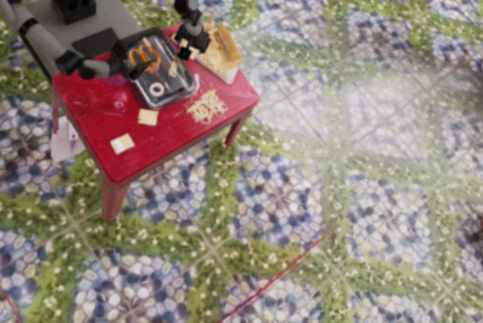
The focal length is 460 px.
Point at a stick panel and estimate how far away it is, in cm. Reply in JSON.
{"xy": [119, 143], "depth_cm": 155.7}
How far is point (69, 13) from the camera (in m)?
2.013
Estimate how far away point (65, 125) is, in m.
2.062
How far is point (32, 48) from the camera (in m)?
2.081
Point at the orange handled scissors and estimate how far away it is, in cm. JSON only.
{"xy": [155, 71], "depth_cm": 170.3}
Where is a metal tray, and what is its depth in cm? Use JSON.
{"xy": [167, 53], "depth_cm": 176.4}
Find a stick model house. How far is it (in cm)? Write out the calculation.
Pixel: (224, 66)
Edge pixels: (207, 67), (231, 36)
Span in pixels = √((231 - 207)² + (67 - 36)²) = 39 px
Real span ≈ 15.7 cm
Depth = focal length · real span / span in pixels = 460 · 15.7 / 39 = 185.2 cm
